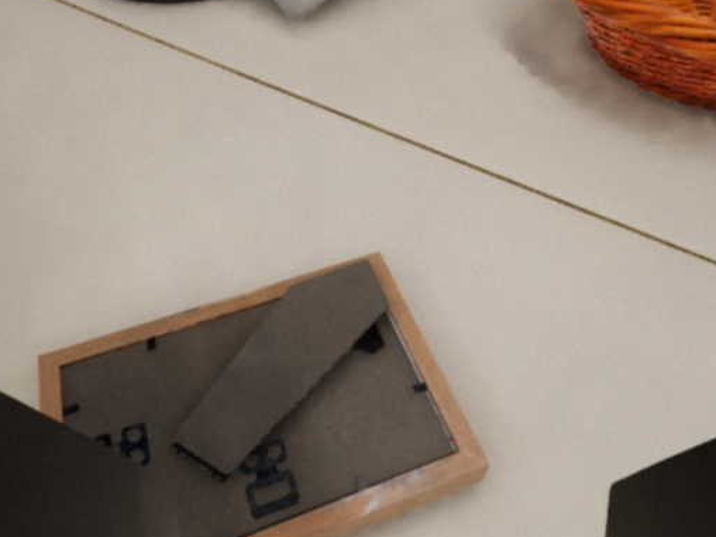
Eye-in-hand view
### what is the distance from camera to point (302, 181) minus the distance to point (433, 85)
roughly -61 mm

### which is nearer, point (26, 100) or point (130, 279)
point (130, 279)

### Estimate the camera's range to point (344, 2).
roughly 518 mm

